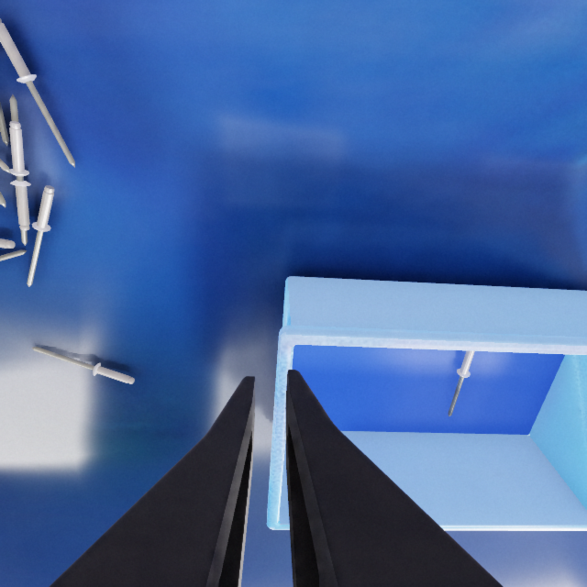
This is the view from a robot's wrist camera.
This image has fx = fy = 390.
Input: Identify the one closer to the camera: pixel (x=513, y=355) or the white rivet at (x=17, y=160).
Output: The nearer one is the white rivet at (x=17, y=160).
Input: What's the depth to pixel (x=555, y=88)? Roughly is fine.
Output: 14 centimeters, roughly.
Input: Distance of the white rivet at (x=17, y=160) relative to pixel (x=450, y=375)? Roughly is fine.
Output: I get 20 centimeters.
